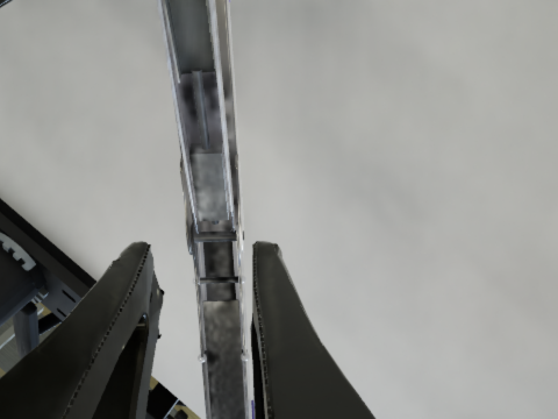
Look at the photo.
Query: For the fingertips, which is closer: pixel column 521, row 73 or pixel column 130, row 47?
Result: Pixel column 521, row 73
